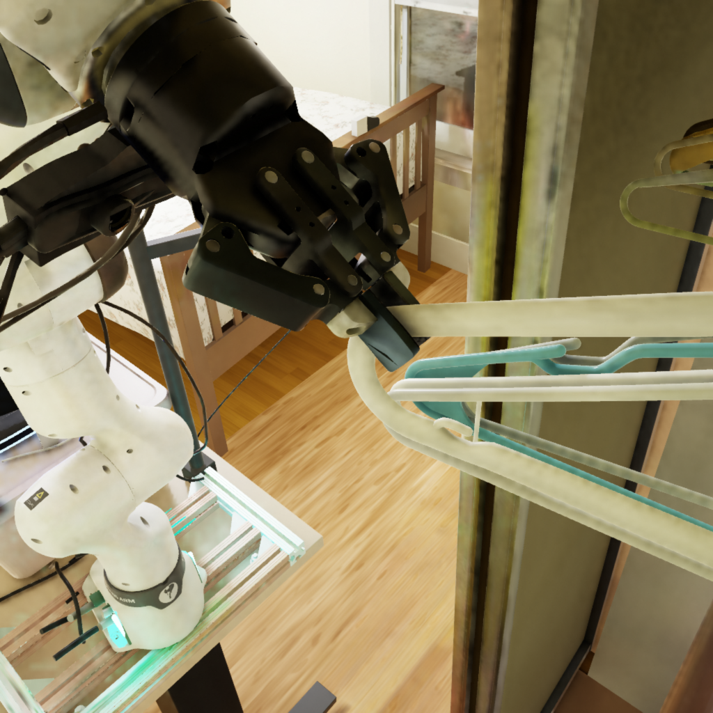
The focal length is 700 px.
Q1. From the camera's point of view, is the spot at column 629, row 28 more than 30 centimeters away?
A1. Yep

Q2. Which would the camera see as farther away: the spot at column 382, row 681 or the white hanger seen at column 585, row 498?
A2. spot at column 382, row 681

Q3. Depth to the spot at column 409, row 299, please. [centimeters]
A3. 32.7

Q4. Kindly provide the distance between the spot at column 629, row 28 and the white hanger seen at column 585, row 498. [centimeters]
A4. 50.1

